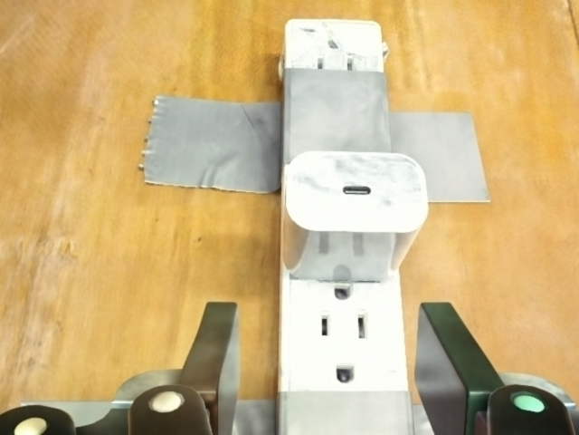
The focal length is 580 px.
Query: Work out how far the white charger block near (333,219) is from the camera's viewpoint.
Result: 169 mm.
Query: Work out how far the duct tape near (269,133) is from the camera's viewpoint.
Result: 260 mm.
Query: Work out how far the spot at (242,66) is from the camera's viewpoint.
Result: 282 mm.
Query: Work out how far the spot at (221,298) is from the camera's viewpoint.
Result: 231 mm.
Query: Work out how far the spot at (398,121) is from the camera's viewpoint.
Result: 270 mm.
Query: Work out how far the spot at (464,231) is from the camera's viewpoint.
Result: 248 mm.
